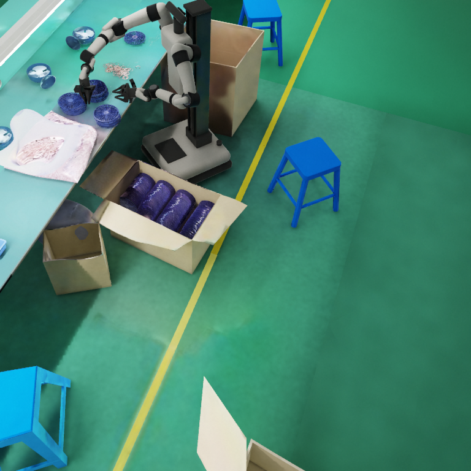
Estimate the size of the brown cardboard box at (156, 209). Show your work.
True size: about 91.9 cm
Edge pixels: (87, 176), (218, 239)
Size in the image = sqrt((218 - 87)^2 + (239 - 176)^2) = 145 px
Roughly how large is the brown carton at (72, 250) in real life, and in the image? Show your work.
True size: about 40.5 cm
Edge pixels: (68, 225), (80, 291)
Size in the image = sqrt((80 - 68)^2 + (291 - 225)^2) = 67 px
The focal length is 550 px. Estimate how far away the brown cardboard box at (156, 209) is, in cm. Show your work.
Depth = focal length * true size / size in the image = 550 * 91.9 / 145 = 348.6 cm
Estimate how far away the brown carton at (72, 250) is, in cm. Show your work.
Depth = focal length * true size / size in the image = 550 * 40.5 / 67 = 332.5 cm
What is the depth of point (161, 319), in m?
3.29
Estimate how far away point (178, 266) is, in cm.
349.2
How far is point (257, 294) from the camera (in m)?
3.43
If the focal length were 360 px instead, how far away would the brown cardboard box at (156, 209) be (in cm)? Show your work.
Depth = focal length * true size / size in the image = 360 * 91.9 / 145 = 228.2 cm
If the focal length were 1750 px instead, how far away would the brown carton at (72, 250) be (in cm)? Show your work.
Depth = focal length * true size / size in the image = 1750 * 40.5 / 67 = 1057.8 cm
